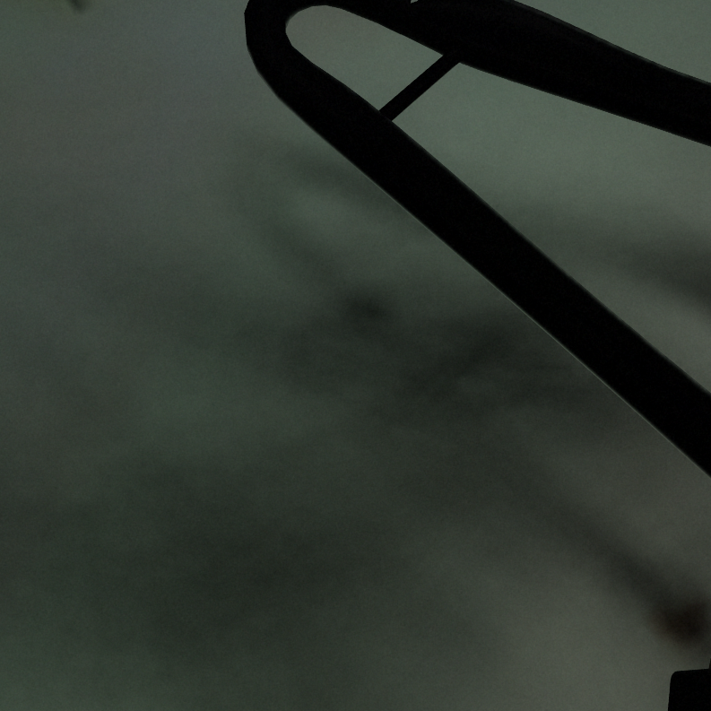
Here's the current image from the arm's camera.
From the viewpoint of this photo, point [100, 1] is 0.20 m away.
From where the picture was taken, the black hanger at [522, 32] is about 0.11 m away.
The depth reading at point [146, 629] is 0.12 m.
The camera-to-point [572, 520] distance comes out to 0.15 m.
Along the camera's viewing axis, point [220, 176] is 0.18 m out.
